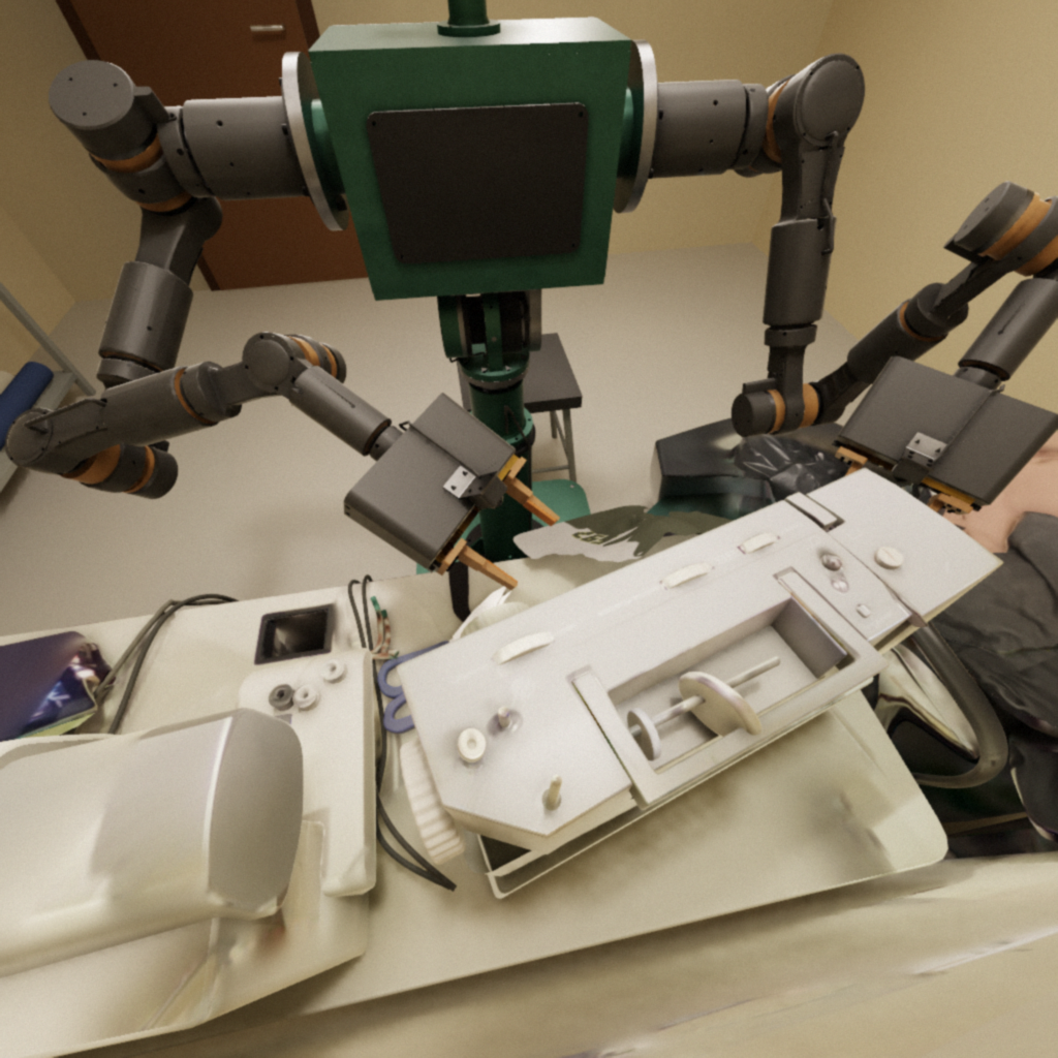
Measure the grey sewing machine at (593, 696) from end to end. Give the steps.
Real size ≈ 38.1 cm
Endpoints: (410, 803), (924, 505)
Size in the image = √((924 - 410)² + (803 - 505)²) = 594 px
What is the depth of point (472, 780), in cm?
22.8
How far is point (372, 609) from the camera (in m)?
0.616
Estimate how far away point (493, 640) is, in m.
0.276
